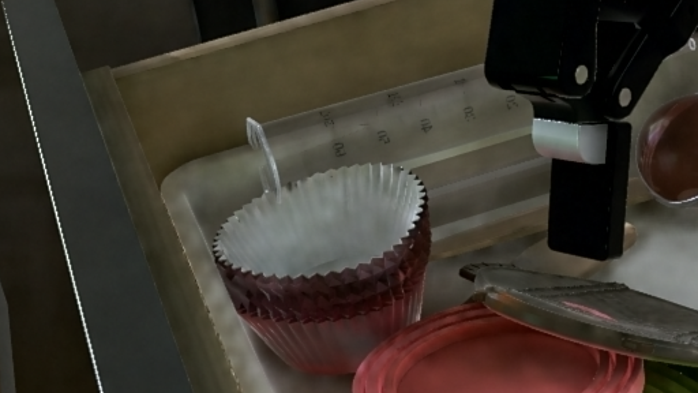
the fluted cup at <374, 231> / the wooden spatula at <532, 216> distance: 7.3 cm
distance from camera to the spot at <420, 324>: 47.7 cm
the wooden spatula at <532, 216> depth value: 54.9 cm
depth reading for the fluted cup at <374, 231>: 51.1 cm
Euclidean distance the tea ball at <683, 131> to the spot at <7, 124>: 46.1 cm
